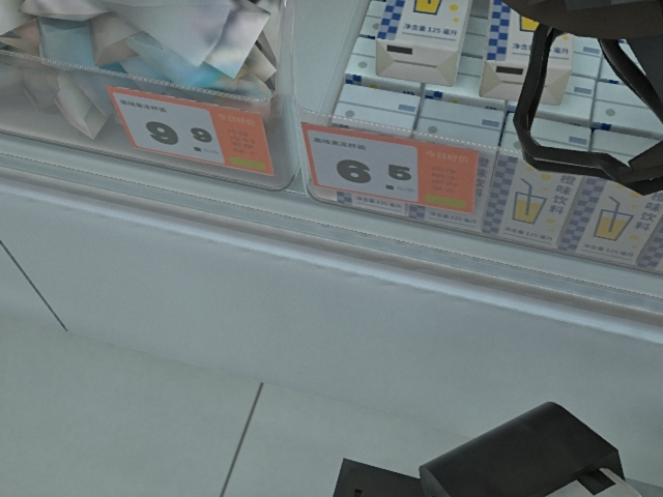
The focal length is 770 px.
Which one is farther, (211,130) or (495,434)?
(211,130)

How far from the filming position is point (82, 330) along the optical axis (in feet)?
3.09

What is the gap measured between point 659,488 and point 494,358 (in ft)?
0.98

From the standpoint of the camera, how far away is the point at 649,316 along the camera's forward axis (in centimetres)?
56.4

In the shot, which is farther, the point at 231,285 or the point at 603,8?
the point at 231,285

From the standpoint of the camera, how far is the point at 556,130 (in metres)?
0.45

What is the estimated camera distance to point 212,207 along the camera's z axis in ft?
1.95

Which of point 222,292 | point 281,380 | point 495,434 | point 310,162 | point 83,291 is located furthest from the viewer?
point 281,380

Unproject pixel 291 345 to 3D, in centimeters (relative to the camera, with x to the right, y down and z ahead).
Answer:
(-4.1, 10.0, 79.4)

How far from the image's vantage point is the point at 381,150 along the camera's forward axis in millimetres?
459

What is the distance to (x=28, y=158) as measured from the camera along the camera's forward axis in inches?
24.13

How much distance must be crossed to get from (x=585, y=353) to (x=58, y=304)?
583 millimetres

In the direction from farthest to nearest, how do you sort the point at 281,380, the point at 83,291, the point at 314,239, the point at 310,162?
1. the point at 281,380
2. the point at 83,291
3. the point at 314,239
4. the point at 310,162

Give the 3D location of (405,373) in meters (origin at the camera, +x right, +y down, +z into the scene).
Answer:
(0.074, 0.125, 0.771)

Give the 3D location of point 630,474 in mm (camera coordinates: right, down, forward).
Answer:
(321, 243, 828)

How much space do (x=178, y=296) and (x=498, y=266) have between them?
0.35 m

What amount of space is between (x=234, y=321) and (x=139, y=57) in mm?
354

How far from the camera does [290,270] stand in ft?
2.16

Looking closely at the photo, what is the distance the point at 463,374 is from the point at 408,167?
32.7 centimetres

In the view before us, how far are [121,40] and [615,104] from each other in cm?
29.9

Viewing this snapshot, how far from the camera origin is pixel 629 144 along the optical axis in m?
0.44

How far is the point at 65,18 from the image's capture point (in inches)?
19.18

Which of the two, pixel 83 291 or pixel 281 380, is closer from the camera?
pixel 83 291
